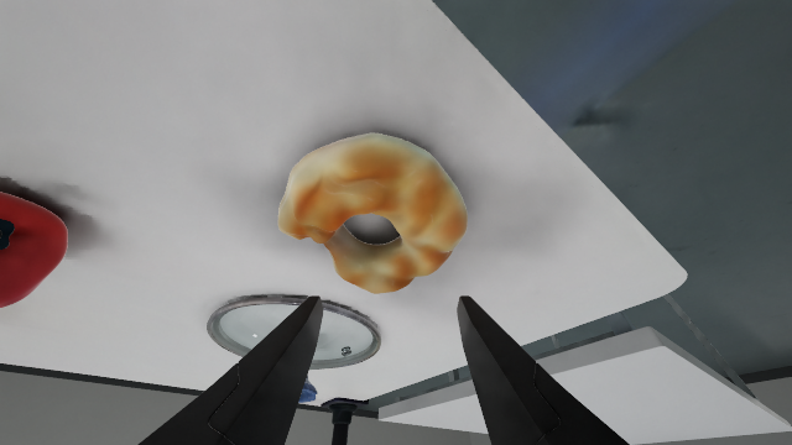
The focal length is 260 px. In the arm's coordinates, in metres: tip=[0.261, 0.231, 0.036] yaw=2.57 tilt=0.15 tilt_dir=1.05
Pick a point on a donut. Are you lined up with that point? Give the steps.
Donut: pixel (420, 213)
Spot straight below the gripper: (391, 204)
Offset right in the picture ≈ 0.014 m
Offset up in the picture ≈ 0.015 m, after correcting for the viewing angle (in raw pixels, the point is below the landing spot)
Picture right, in the arm's axes = (cos(yaw), sin(yaw)) = (cos(2.57), sin(2.57)) = (-0.841, 0.541)
Picture up, in the arm's axes = (-sin(yaw), cos(yaw)) = (-0.541, -0.841)
Move = offset right × picture right + offset up × picture up = 0.014 × (-0.841, 0.541) + 0.015 × (-0.541, -0.841) = (-0.020, -0.005) m
New position = tip + move = (0.261, 0.231) + (-0.020, -0.005) = (0.241, 0.226) m
Distance to move = √((-0.020)² + (-0.005)²) = 0.021 m
Lined up (within 0.02 m)? 0.021 ≥ 0.02, so no
